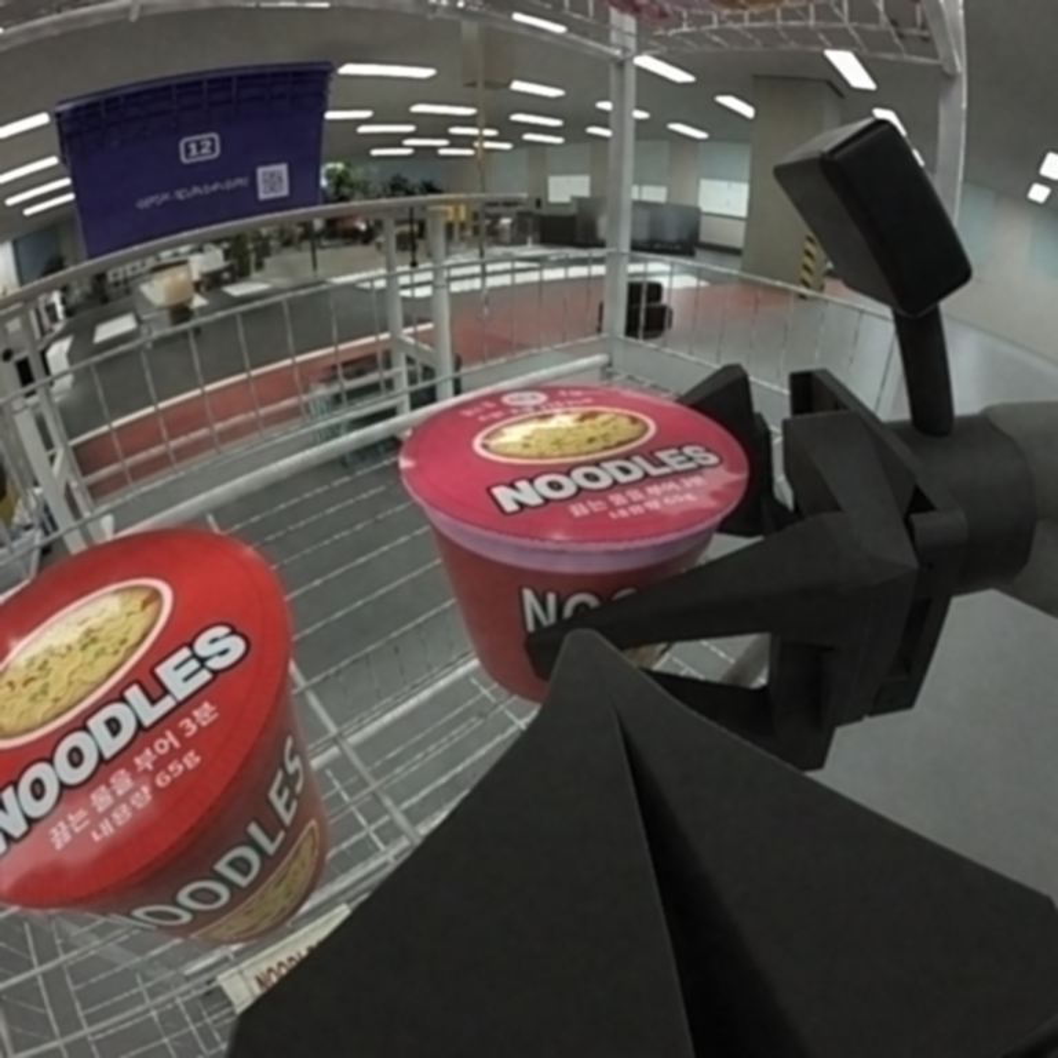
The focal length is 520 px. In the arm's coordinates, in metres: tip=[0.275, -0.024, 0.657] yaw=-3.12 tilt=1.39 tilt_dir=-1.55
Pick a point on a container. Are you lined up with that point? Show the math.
Container: at (606, 511)
Where the gripper would land, going straight down: (534, 989)
Offset right in the image ≈ 0.008 m
Offset up in the image ≈ 0.033 m
Image right, in the arm's axes = (cos(yaw), sin(yaw)) = (cos(-3.12), sin(-3.12)) = (-1.000, -0.022)
Image up, in the arm's axes = (-sin(yaw), cos(yaw)) = (0.022, -1.000)
Move = offset right × image right + offset up × image up = 0.008 × (-1.000, -0.022) + 0.033 × (0.022, -1.000) = (-0.007, -0.033) m
Target = tip + move = (0.275, -0.024) + (-0.007, -0.033) = (0.268, -0.057) m
Distance to move = √((-0.007)² + (-0.033)²) = 0.034 m
Lined up (within 0.02 m)? 0.034 ≥ 0.02, so no
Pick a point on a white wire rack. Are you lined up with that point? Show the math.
White wire rack: at (610, 371)
Where the gripper would land, going straight down: (534, 989)
Offset right in the image ≈ 0.060 m
Offset up in the image ≈ 0.367 m
Image right, in the arm's axes = (cos(yaw), sin(yaw)) = (cos(-3.12), sin(-3.12)) = (-1.000, -0.022)
Image up, in the arm's axes = (-sin(yaw), cos(yaw)) = (0.022, -1.000)
Move = offset right × image right + offset up × image up = 0.060 × (-1.000, -0.022) + 0.367 × (0.022, -1.000) = (-0.052, -0.368) m
Target = tip + move = (0.275, -0.024) + (-0.052, -0.368) = (0.223, -0.392) m
Distance to move = √((-0.052)² + (-0.368)²) = 0.372 m
Lined up (within 0.02 m)? 0.372 ≥ 0.02, so no
